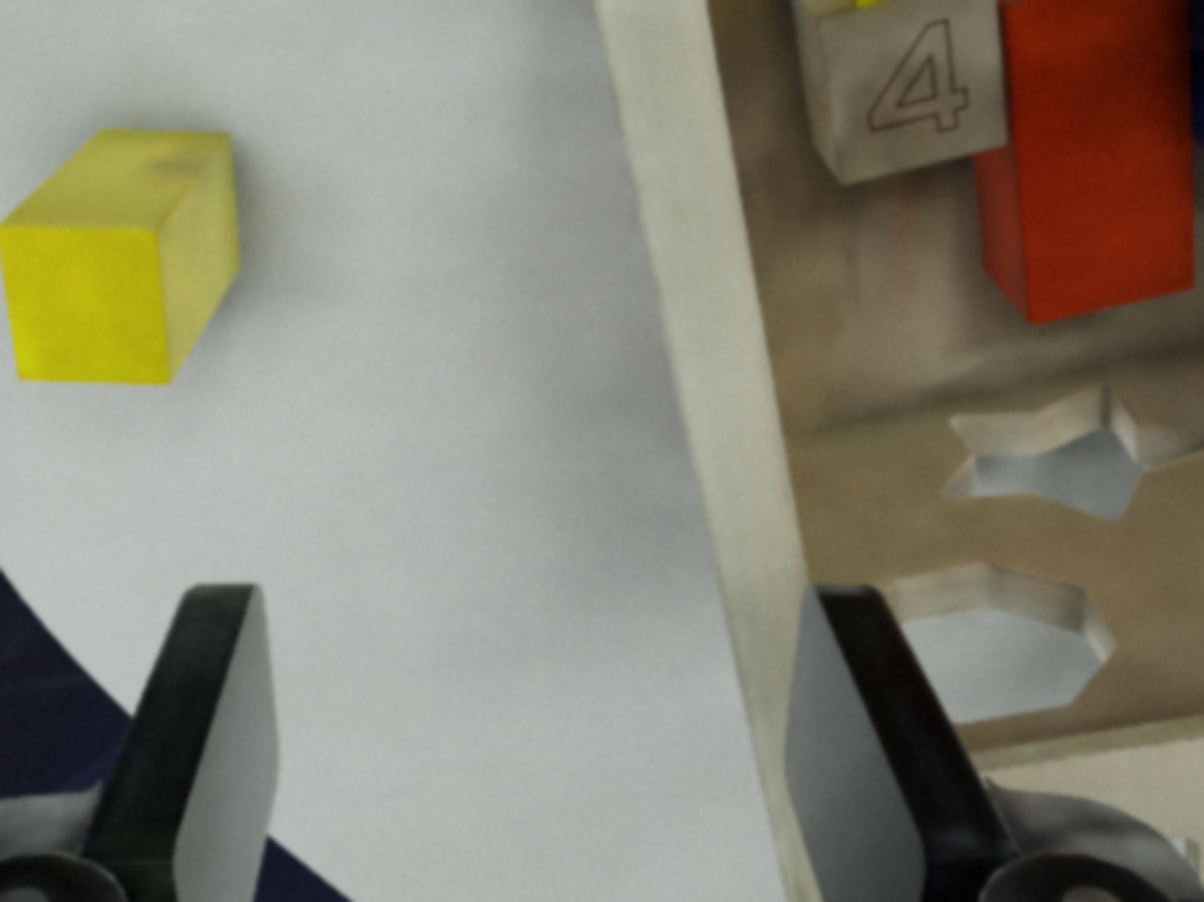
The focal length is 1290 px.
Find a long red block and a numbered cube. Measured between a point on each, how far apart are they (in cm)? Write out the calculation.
Long red block: at (1095, 116), depth ≈ 22.1 cm
Numbered cube: at (927, 110), depth ≈ 22.2 cm
Difference in the image plane ≈ 2.8 cm
Depth difference = 22.2 - 22.1 = 0.1 cm
Total distance = √(difference in the image plane² + depth difference²) = √(2.8² + 0.1²) = 2.8 cm
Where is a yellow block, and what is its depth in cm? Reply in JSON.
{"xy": [161, 212], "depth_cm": 22.7}
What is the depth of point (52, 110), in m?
0.271
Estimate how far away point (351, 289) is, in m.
0.287
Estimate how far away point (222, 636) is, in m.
0.105
